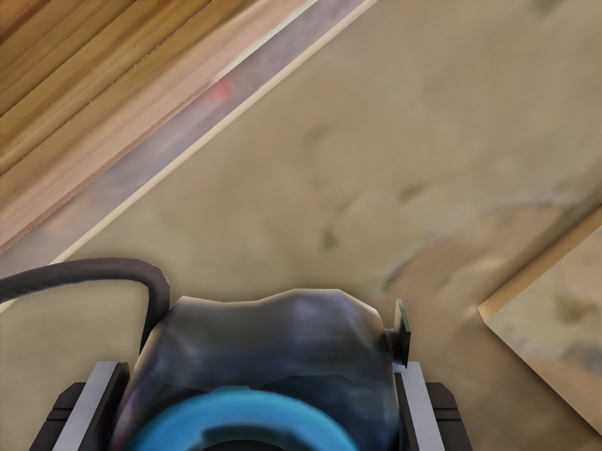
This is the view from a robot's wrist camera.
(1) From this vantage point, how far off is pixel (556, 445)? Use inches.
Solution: 8.2 in
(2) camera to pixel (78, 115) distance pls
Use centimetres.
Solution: 88.3 cm
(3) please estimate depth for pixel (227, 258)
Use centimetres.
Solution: 18.7 cm
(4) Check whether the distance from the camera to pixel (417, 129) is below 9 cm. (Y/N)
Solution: N
